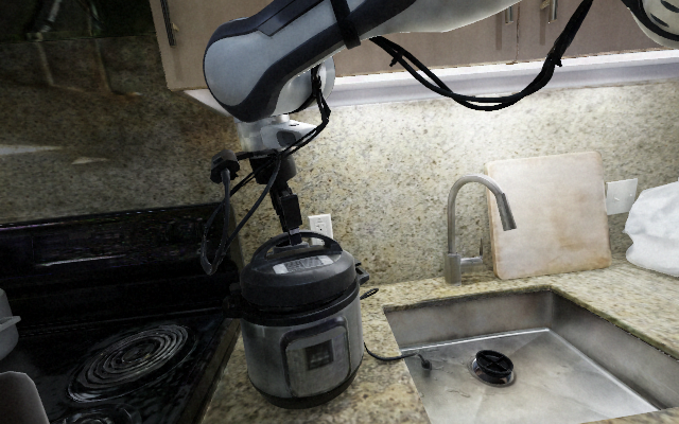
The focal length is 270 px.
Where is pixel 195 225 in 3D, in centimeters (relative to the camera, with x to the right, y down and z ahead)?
(-37.4, 3.5, 70.7)

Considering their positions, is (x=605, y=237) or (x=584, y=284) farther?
(x=605, y=237)

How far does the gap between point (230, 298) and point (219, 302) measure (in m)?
0.287

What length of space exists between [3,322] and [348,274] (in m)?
0.779

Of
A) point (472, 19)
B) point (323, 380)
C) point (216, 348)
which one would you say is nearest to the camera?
point (472, 19)

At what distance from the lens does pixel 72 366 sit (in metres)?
0.572

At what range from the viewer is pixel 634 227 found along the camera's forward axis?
2.791 ft

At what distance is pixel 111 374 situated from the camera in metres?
0.523

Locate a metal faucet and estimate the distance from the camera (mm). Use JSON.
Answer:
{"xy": [460, 263], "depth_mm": 845}

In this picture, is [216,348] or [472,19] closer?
[472,19]

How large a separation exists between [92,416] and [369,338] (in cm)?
51.5

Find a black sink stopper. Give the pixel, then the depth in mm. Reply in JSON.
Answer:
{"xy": [494, 361], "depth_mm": 710}

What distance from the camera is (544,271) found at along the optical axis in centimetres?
85.9

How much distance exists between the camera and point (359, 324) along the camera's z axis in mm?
518

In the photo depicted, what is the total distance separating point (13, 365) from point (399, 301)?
3.007ft

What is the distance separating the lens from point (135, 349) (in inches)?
23.44

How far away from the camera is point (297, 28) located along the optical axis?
243mm

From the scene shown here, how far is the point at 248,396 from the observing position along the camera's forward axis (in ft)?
1.710

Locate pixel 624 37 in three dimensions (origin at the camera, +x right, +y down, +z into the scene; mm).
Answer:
(559, -342, 532)
